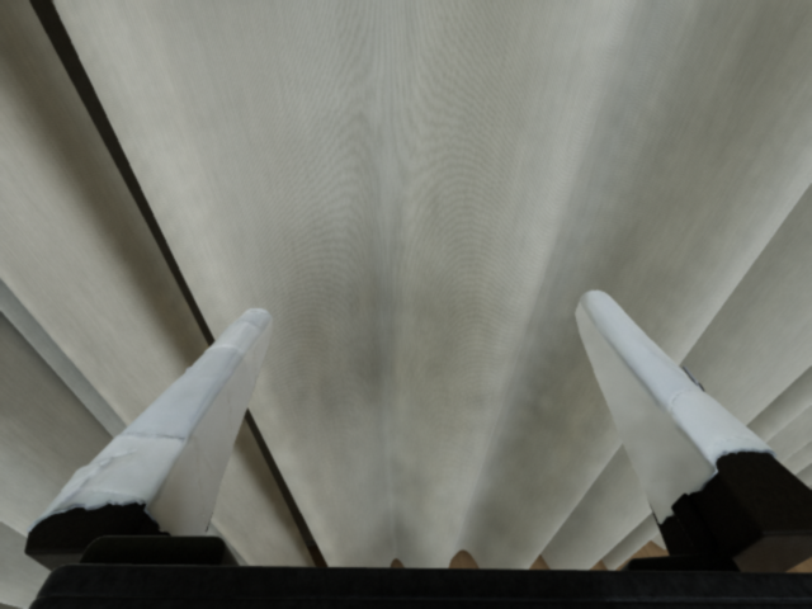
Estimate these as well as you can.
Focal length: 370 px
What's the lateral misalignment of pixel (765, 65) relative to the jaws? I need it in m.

Right by 0.214 metres

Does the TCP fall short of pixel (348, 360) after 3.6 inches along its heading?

Yes

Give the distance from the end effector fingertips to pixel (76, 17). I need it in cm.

18.7 centimetres

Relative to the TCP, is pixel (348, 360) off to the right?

No

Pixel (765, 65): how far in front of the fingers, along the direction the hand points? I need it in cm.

16.3 centimetres

